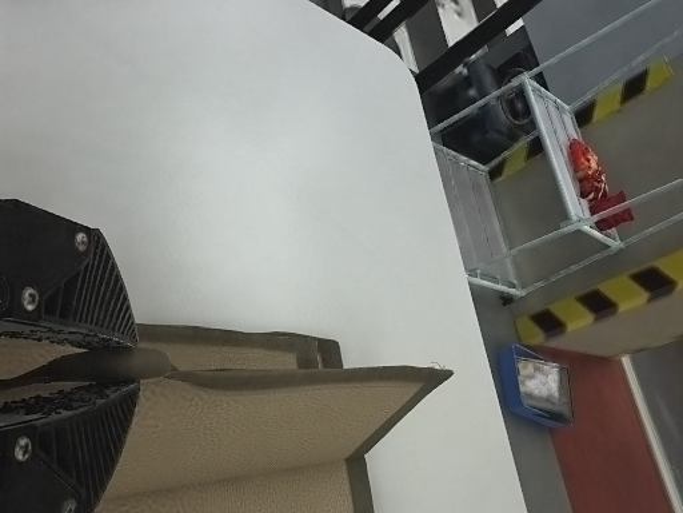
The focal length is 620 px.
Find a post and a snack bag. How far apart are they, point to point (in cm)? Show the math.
Post: pixel (486, 30), depth ~ 195.5 cm
Snack bag: pixel (595, 185), depth ~ 188.9 cm
Gap in the image plane ~ 58.8 cm
Depth gap = 195.5 - 188.9 = 6.6 cm
Distance = sqrt(gap in the image plane**2 + depth gap**2) = sqrt(58.8**2 + 6.6**2) = 59.2 cm
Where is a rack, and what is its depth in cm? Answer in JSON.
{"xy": [544, 112], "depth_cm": 197.0}
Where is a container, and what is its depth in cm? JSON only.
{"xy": [547, 406], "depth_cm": 198.9}
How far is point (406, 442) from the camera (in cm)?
41.3
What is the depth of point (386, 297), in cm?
46.4
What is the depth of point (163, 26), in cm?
42.4
